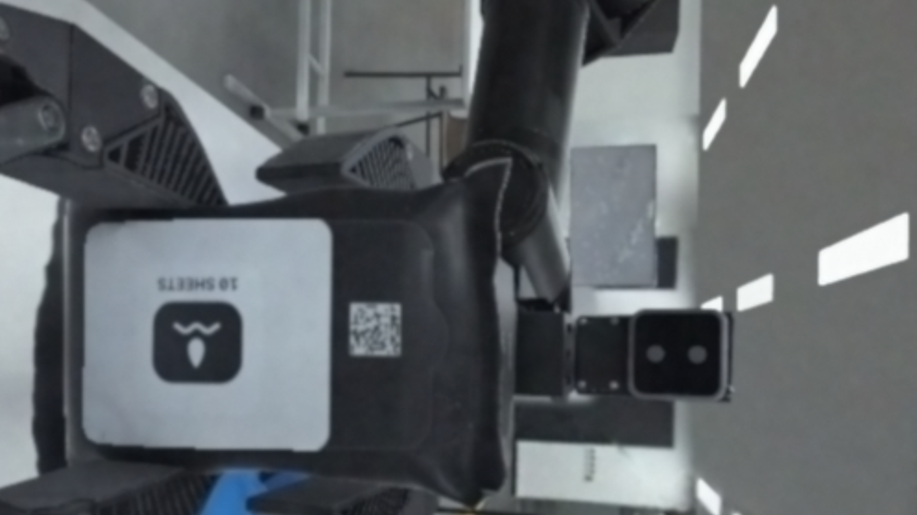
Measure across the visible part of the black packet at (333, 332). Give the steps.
Physical span ≈ 12.7 cm
Edge pixels: (33, 329), (501, 335)
Span in pixels = √((501 − 33)² + (335 − 329)²) = 468 px
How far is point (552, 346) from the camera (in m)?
0.311
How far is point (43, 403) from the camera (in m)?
0.174
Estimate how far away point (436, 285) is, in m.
0.152
